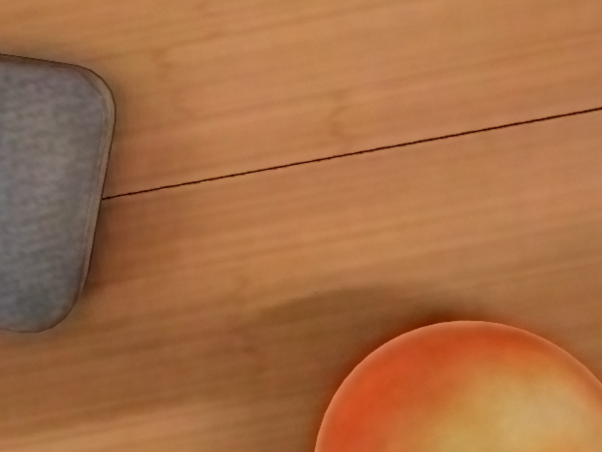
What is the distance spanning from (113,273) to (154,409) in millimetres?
37

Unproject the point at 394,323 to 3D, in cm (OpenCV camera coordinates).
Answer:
(2.4, 2.5, 30.3)

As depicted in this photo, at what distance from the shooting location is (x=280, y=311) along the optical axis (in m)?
0.300

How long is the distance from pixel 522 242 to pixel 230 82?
8.5 cm

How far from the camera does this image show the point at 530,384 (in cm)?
24.7

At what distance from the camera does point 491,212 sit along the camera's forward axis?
30.2 centimetres

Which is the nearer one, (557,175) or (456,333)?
(456,333)

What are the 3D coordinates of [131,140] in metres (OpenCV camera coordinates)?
(-0.043, -0.022, 0.290)

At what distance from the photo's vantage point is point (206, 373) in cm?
30.0

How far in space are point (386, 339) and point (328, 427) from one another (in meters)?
0.044

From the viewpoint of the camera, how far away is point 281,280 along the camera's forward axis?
0.299 meters

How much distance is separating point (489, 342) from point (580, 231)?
61mm

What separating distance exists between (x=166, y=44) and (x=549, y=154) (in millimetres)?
101

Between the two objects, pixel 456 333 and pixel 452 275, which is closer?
pixel 456 333

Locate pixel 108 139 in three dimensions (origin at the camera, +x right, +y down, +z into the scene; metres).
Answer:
(-0.045, -0.020, 0.269)

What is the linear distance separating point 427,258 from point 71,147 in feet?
0.320

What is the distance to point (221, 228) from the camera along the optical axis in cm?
29.5

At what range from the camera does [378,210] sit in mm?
299

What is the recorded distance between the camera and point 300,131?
29.4cm

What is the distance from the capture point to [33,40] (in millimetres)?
284
